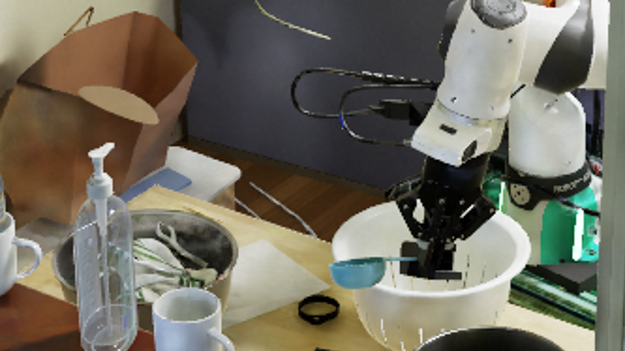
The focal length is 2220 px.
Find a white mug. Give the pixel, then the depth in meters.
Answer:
(194, 342), 2.663 meters

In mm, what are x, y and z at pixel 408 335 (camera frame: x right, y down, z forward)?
(127, 211, 2953)

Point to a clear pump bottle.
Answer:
[115,241]

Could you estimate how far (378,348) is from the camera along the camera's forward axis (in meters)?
3.069

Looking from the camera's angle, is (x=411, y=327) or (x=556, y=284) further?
(x=556, y=284)

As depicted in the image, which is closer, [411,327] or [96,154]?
[96,154]

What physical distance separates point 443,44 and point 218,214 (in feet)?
2.748

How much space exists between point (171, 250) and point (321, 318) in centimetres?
23.4

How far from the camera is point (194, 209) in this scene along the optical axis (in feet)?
11.251

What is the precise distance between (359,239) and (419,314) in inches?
7.04

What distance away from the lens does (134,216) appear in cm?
314.3

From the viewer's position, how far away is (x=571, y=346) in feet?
10.051

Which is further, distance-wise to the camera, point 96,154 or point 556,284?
point 556,284

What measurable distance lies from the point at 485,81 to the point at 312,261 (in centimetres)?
75.4

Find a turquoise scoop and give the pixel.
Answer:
(359,273)

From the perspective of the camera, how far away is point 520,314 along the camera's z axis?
3.139 meters

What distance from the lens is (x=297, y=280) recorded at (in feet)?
10.599

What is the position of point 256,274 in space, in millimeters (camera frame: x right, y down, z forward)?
(-82, 145, 3248)

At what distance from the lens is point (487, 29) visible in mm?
2570

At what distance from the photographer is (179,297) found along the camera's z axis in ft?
8.928
